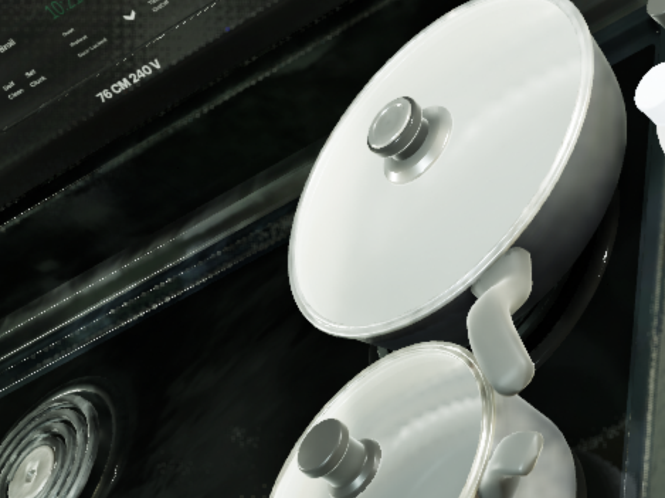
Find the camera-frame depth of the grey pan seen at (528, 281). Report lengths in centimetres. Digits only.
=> 213
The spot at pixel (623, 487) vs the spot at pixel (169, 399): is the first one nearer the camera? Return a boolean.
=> true
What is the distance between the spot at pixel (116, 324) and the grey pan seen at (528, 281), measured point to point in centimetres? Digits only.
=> 56
